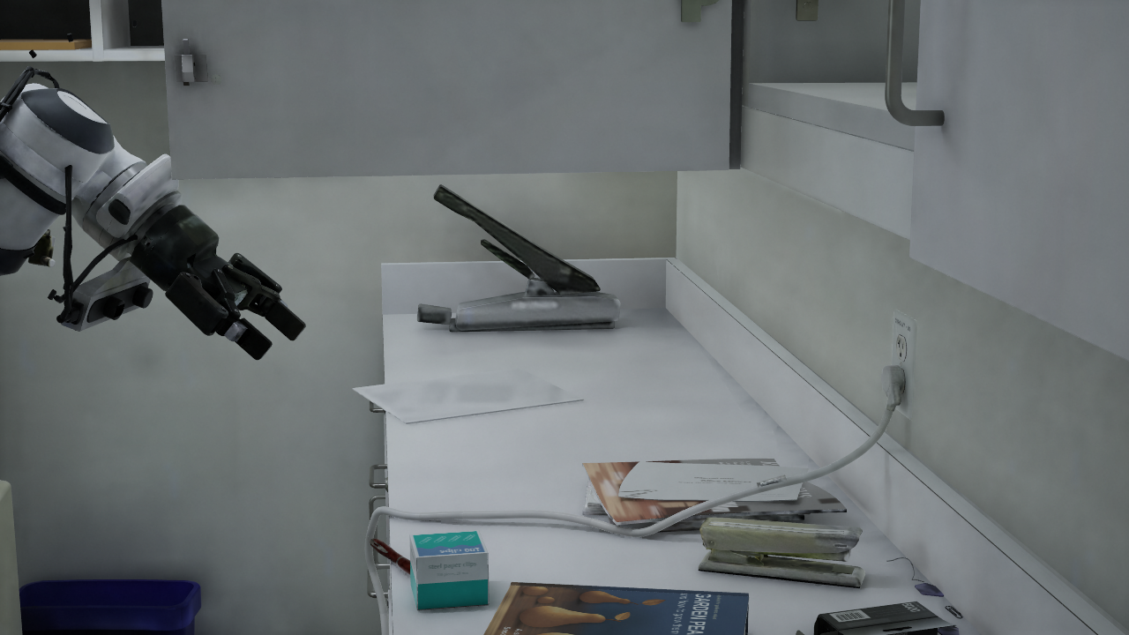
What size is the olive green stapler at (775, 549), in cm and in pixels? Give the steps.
Real span: about 15.7 cm
Edges: (703, 544), (849, 556)
Span in the image = sqrt((849 - 703)^2 + (556 - 544)^2) = 146 px
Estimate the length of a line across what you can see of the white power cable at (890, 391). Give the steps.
Real span: about 7.4 cm
Edges: (886, 428), (894, 365)
Span in the image = sqrt((894 - 886)^2 + (428 - 365)^2) = 64 px
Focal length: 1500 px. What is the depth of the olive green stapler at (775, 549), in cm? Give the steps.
Depth = focal length * real span / span in the image = 1500 * 15.7 / 146 = 161.3 cm
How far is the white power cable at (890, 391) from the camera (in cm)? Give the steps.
Depth = focal length * real span / span in the image = 1500 * 7.4 / 64 = 173.4 cm
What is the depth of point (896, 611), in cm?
147.1
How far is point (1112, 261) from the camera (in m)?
0.576
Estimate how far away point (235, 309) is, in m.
1.396
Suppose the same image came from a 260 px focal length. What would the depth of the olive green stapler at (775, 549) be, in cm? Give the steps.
Depth = focal length * real span / span in the image = 260 * 15.7 / 146 = 28.0 cm
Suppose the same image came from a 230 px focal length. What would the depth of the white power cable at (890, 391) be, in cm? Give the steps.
Depth = focal length * real span / span in the image = 230 * 7.4 / 64 = 26.6 cm
